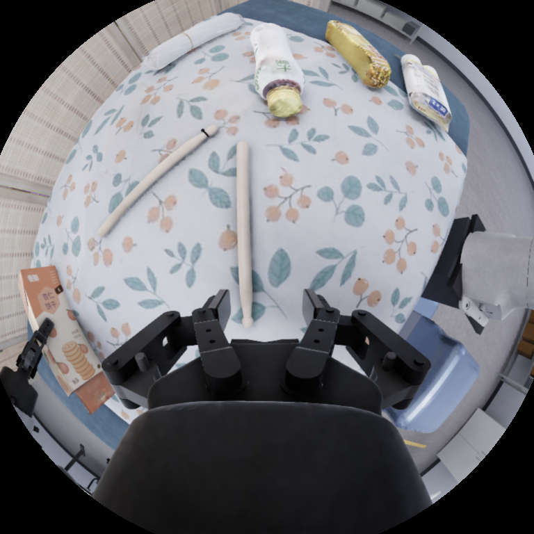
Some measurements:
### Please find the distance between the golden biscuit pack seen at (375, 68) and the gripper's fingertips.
39.2 centimeters.

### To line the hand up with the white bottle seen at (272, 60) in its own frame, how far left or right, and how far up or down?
Right by 0.7 centimeters; up by 28.7 centimeters.

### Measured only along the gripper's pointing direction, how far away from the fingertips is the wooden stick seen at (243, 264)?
8.0 centimeters.

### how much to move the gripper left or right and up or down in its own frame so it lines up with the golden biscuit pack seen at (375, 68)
Right by 17.6 centimeters; up by 33.5 centimeters.

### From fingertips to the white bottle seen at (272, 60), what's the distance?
29.8 centimeters.

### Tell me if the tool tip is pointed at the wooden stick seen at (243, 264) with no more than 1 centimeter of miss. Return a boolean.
False

